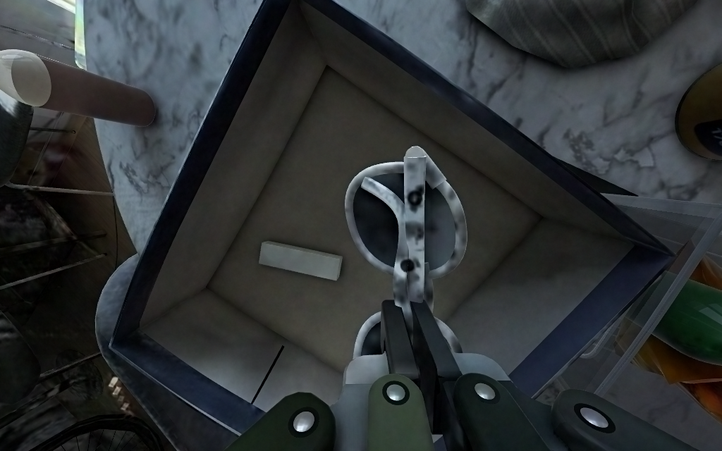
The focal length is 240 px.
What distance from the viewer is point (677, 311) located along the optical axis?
0.510ft

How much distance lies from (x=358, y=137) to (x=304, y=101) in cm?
6.8

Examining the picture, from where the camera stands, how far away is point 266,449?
1.62 inches

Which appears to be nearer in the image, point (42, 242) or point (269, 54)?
point (269, 54)

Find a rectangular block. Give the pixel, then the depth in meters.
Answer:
[269, 257], 0.281 meters

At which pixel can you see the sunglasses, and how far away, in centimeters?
(386, 208), 10.1 centimeters

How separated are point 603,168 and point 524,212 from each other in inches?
3.03

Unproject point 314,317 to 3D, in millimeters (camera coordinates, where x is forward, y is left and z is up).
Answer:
(306, 59, -117)

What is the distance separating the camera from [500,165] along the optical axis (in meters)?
0.194

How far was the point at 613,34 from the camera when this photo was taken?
7.77 inches

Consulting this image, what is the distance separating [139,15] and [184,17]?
60mm

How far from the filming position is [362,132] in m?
0.260

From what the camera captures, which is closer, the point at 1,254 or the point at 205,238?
the point at 205,238

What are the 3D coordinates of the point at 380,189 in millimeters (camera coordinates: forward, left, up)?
(92, -7, 14)

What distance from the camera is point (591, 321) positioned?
0.150m

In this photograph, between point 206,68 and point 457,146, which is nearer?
point 457,146

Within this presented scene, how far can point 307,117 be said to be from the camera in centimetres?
26.7

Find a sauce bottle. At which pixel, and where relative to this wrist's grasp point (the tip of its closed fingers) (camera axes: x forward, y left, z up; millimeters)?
(27, 73), offset (102, 294, 165)

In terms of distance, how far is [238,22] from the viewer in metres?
0.264

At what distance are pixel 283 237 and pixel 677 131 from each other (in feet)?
1.291
